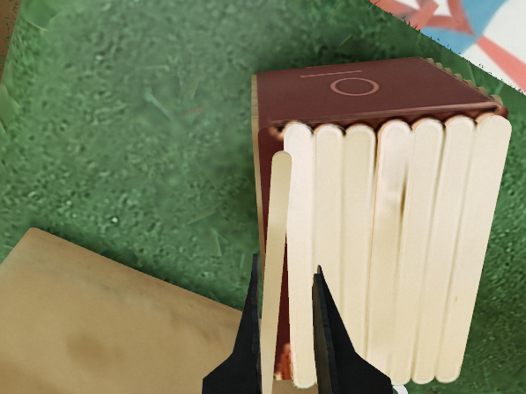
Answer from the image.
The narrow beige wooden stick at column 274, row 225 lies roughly 0.016 m from the fingertips.
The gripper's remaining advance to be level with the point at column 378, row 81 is 0.066 m.
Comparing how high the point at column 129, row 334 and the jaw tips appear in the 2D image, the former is lower.
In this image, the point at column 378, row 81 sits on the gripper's right.
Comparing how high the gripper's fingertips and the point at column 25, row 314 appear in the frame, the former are higher.
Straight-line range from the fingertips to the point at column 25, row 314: 0.124 m.
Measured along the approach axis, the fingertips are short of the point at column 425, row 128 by 0.026 m.
